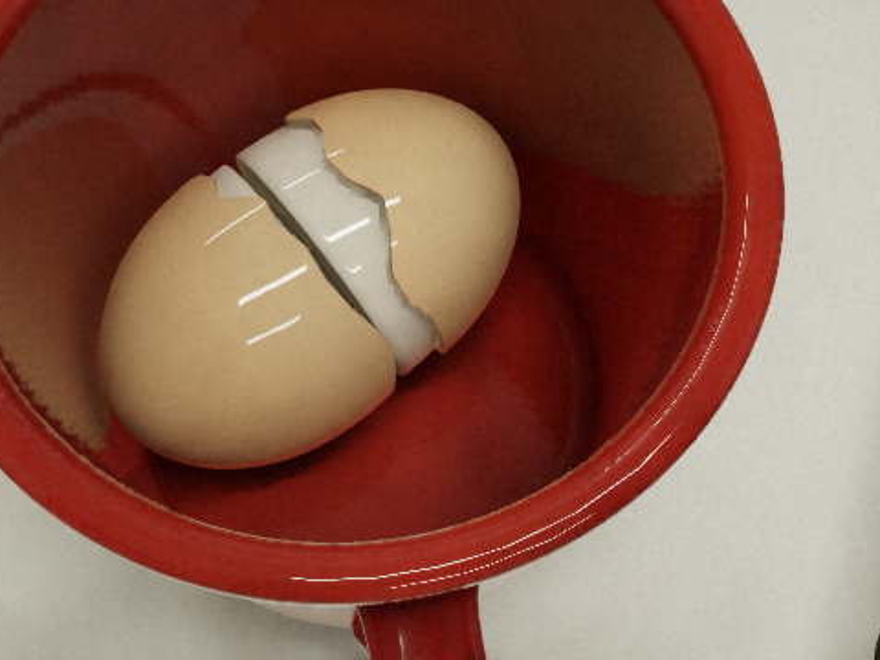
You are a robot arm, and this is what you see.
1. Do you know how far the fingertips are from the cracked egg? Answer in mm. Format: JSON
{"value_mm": 58}
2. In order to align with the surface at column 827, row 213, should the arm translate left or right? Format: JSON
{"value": "right"}
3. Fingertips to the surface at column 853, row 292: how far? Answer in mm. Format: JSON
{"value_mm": 136}
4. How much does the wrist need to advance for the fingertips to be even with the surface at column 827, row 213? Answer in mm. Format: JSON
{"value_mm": 109}
